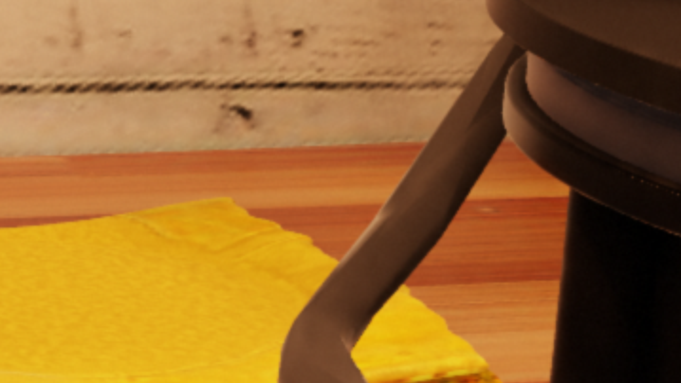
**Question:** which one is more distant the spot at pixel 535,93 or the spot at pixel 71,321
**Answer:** The spot at pixel 71,321, by depth.

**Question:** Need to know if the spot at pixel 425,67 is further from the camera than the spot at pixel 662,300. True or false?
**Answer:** True

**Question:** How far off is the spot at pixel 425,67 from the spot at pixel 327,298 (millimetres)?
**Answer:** I'd say 422mm.

